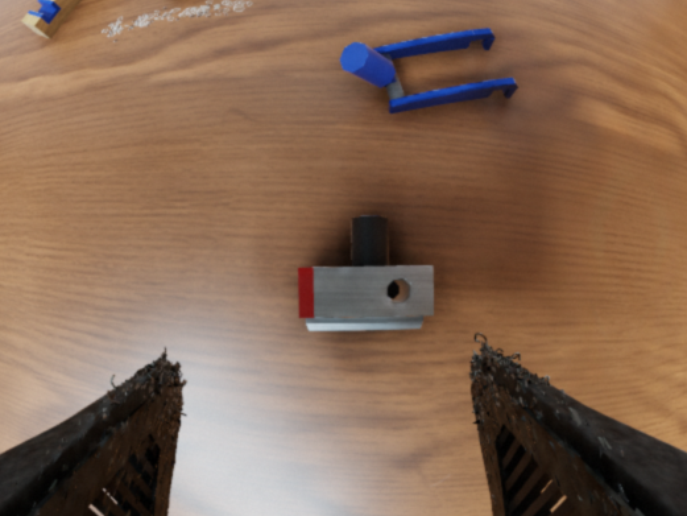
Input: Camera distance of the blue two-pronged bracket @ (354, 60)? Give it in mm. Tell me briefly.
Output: 130 millimeters or so.
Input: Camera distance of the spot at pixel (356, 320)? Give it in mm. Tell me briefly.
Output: 136 millimeters or so.
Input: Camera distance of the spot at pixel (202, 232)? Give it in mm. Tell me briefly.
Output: 155 millimeters or so.
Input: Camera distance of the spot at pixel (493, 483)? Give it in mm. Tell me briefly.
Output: 66 millimeters or so.
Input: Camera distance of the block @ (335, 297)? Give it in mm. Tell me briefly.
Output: 129 millimeters or so.
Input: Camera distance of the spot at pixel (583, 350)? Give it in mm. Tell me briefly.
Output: 151 millimeters or so.
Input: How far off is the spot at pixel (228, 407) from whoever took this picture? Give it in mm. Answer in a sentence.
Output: I'd estimate 150 millimeters.
